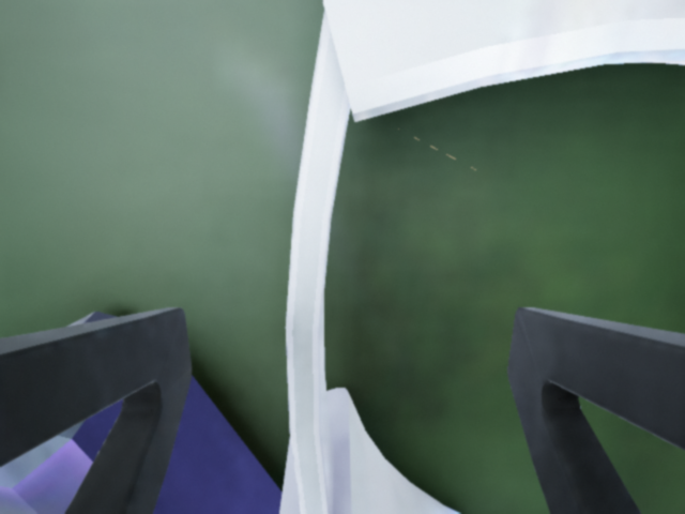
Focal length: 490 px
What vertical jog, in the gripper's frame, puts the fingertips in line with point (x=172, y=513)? down: 6.7 centimeters
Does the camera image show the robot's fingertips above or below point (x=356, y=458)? above
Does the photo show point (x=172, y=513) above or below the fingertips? below
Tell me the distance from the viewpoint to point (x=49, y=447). 11.3 centimeters
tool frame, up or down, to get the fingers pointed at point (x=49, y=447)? down
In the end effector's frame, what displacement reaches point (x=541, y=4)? right: 3.1 centimeters; up: 5.6 centimeters; forward: 1.0 centimeters
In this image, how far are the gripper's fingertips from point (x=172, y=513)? 8.5 centimeters
